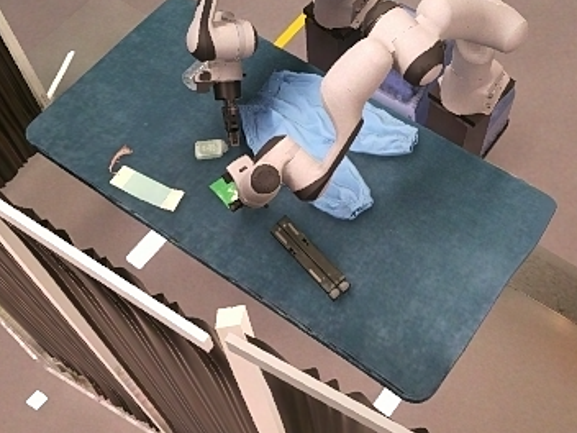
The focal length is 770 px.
In this image, is the pale green bookmark @ (136, 182) over 5 m away from the camera? Return a boolean.
=> false
What's the camera depth reading for the folded stand @ (330, 274) in m?
=> roughly 1.99 m
depth from camera for the spot at pixel (435, 61)
(Unit: m)
=> roughly 1.70 m
Estimate how far from the lens the spot at pixel (276, 59) is. (Unit: m)
=> roughly 2.37 m
